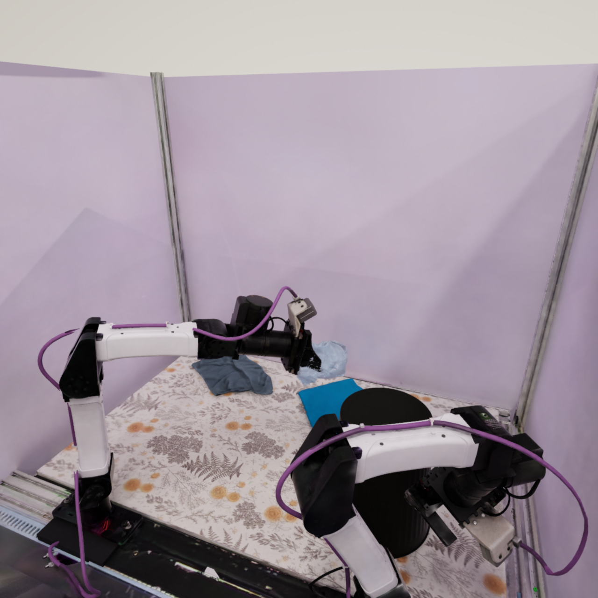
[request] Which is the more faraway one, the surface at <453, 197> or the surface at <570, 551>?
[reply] The surface at <453, 197>
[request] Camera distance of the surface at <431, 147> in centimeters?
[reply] 115.4 cm
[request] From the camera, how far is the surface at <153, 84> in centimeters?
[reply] 134.8 cm
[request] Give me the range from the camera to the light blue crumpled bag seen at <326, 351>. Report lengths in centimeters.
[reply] 93.2 cm
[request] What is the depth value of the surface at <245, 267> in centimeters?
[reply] 151.4 cm
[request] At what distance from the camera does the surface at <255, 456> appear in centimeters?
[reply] 114.6 cm
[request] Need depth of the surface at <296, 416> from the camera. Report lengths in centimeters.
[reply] 129.6 cm
